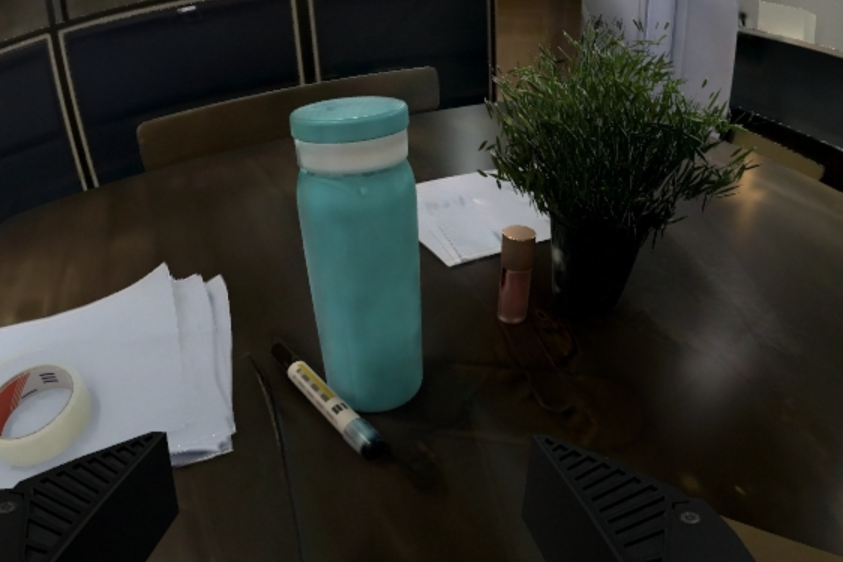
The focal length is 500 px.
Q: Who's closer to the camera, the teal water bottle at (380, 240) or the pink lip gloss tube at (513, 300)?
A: the teal water bottle
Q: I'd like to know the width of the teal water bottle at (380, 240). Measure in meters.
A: about 0.066 m
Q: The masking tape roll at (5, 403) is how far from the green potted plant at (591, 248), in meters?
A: about 0.490 m
